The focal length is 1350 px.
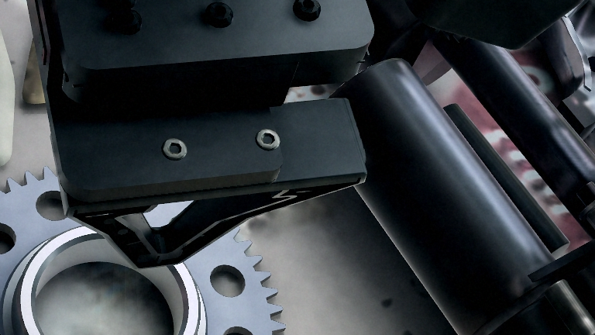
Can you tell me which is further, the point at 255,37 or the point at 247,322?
the point at 247,322

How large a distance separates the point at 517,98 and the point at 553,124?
1.5 cm

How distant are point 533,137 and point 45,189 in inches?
6.45

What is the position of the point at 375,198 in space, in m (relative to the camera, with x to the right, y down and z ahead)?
(0.026, 0.010, 0.454)

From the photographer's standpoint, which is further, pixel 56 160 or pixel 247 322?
pixel 247 322

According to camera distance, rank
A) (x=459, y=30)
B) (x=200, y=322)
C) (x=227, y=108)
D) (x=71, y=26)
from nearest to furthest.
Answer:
(x=71, y=26)
(x=227, y=108)
(x=459, y=30)
(x=200, y=322)

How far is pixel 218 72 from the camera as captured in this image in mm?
273

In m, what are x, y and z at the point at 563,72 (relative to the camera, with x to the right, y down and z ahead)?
(0.104, -0.037, 0.527)

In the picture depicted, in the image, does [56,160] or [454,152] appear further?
[454,152]

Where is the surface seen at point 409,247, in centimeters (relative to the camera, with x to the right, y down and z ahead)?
(3.7, 2.7, 44.8)

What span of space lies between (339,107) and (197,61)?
0.150 feet

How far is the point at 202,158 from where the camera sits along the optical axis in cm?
28.1

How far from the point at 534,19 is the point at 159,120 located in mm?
99

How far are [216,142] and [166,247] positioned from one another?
70 mm

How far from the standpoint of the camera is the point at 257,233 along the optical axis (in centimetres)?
46.5

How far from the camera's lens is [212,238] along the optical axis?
0.344 m

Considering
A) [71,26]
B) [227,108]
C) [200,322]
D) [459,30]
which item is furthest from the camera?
[200,322]

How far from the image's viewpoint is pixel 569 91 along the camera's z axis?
20.55 inches

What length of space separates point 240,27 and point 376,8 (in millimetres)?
201

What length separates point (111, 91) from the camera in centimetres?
27.0

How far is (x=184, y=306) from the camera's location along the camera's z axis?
42.4cm

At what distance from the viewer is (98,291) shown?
1.439 ft

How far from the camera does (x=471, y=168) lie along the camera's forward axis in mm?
448
